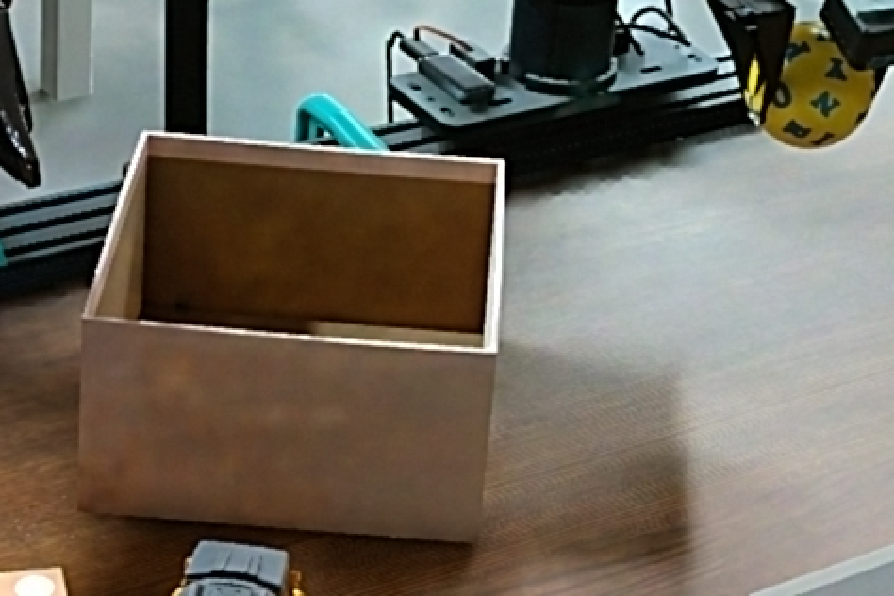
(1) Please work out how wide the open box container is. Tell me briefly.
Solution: Around 183 millimetres across.
